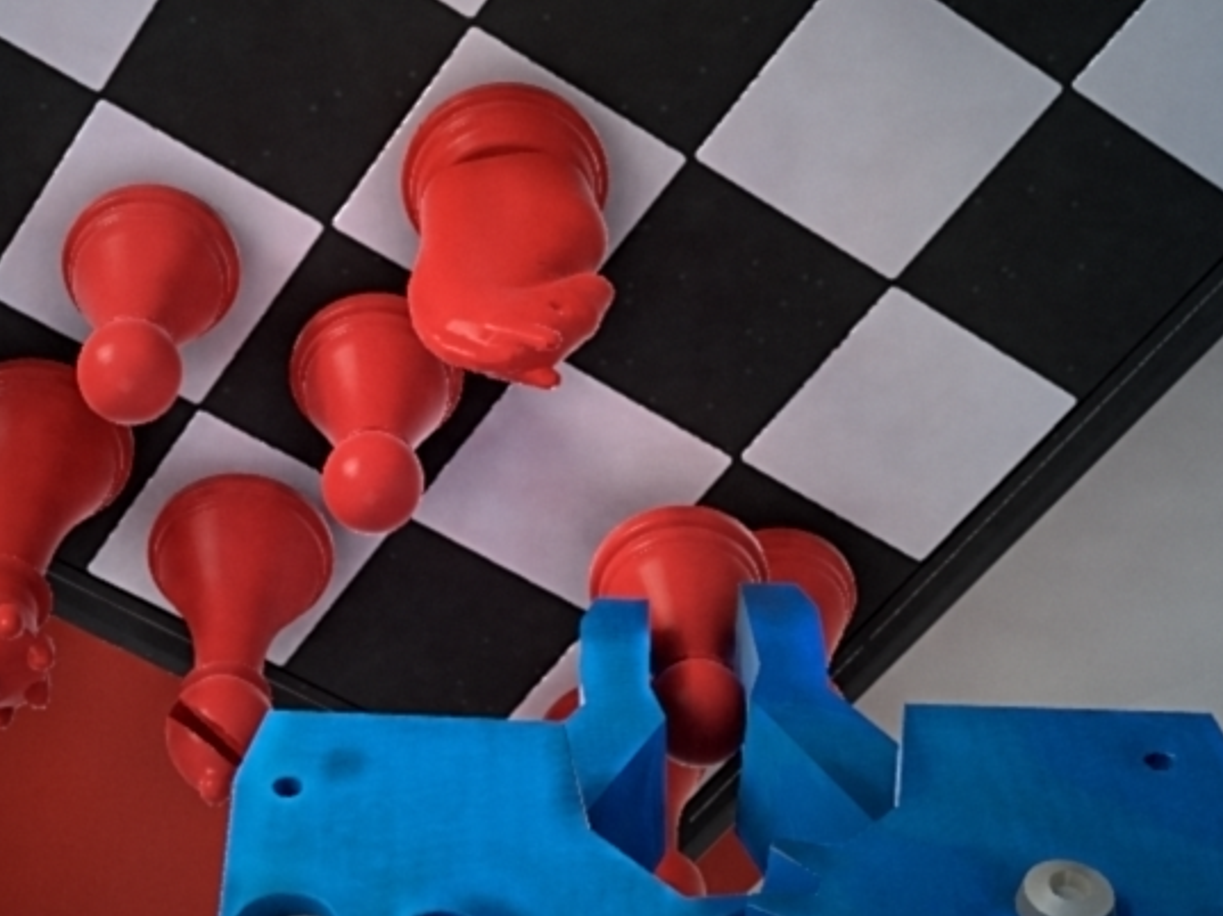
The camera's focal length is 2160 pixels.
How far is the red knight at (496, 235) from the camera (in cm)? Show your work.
Physical span ≈ 1.4 cm
Edges: (421, 237), (607, 234)
Apparent span = √((607 - 421)² + (237 - 234)²) = 186 px
Distance = focal length · physical span / apparent span = 2160 · 1.4 / 186 = 16.3 cm
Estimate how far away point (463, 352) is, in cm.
15.4
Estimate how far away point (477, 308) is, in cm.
15.6
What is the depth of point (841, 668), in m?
0.210
